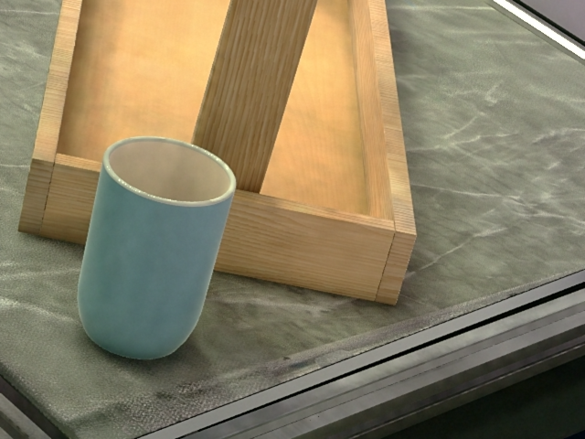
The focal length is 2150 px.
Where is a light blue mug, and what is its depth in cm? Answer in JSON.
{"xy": [131, 280], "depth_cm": 118.1}
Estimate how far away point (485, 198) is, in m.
1.493
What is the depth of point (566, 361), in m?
1.404
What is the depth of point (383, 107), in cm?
145.8
